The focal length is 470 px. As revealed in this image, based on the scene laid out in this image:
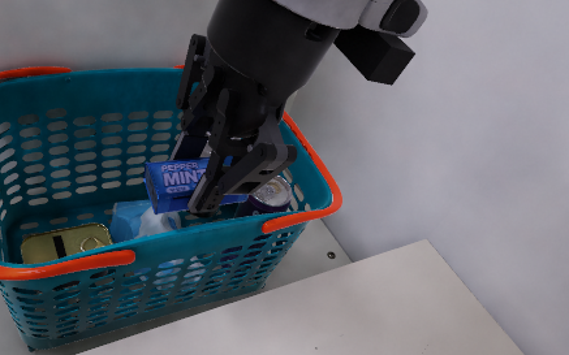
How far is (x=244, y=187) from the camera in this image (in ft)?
1.05

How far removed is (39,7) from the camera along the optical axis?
17.88 inches

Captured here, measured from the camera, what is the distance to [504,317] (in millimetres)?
526

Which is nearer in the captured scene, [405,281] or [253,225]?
[253,225]

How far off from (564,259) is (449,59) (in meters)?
0.23

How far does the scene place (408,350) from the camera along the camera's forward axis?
469 mm

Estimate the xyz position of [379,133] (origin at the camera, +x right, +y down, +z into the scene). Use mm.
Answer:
(124, -58, 630)

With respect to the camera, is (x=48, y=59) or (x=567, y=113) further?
(x=48, y=59)

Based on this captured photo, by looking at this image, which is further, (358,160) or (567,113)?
(358,160)

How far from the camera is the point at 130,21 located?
0.52 m

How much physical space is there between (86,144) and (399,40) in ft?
1.50

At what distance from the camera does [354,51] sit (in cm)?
31.4

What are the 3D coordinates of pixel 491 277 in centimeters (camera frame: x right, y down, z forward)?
(22.4, 10.9, 53.1)

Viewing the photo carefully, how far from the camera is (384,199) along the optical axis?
0.64 m

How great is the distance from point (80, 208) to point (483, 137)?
50.9 centimetres

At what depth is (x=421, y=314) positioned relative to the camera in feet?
1.66

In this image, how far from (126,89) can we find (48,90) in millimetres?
89
